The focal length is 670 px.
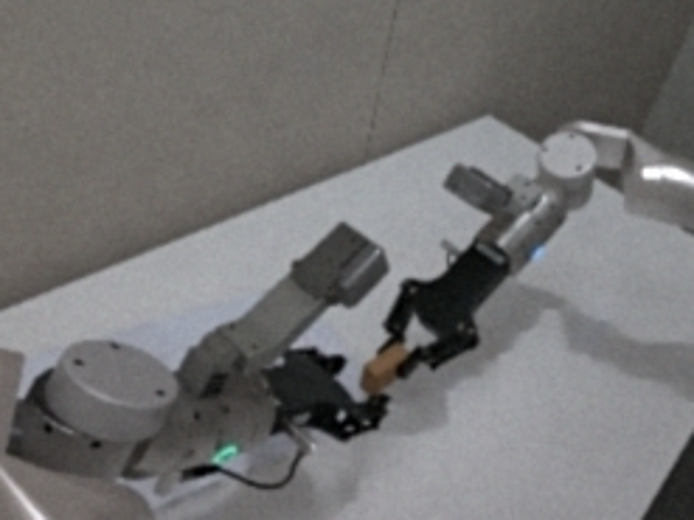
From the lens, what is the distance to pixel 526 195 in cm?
59.6

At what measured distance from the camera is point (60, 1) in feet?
1.943

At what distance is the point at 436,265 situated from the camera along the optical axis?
87.3cm

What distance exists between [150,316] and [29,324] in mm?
109

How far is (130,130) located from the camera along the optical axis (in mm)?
716

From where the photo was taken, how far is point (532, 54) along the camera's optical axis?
128.0cm

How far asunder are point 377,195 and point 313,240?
15.3 cm

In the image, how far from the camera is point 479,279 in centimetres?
61.3

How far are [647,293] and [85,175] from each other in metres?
0.719

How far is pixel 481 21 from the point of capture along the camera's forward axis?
107.7cm

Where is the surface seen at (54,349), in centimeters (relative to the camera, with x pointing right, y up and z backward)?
(-27.2, -8.4, -68.4)

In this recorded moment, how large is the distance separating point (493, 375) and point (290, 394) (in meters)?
0.330

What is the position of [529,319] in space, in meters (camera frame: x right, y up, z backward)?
(0.232, -0.074, -0.818)

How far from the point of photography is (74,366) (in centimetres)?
33.7

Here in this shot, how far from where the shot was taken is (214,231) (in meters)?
0.858

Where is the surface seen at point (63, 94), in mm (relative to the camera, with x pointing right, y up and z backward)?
(-251, 151, -642)
